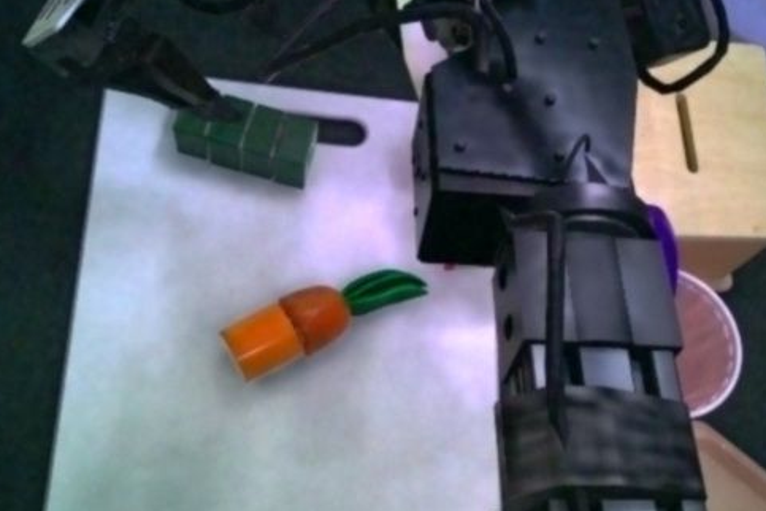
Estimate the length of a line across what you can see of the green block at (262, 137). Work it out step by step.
Actual size ≈ 4.9 cm
Opposite edges: (254, 175), (269, 106)
Size in the image = √((269 - 254)² + (175 - 106)²) = 71 px
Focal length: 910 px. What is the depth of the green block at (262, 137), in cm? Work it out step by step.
Distance from the camera = focal length × actual size / size in the image = 910 × 4.9 / 71 = 62.8 cm
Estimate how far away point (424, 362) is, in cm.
61.8
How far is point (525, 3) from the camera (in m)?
0.287
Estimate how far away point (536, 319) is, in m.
0.230
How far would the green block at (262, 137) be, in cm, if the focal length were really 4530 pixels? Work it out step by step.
Distance from the camera = focal length × actual size / size in the image = 4530 × 4.9 / 71 = 312.6 cm
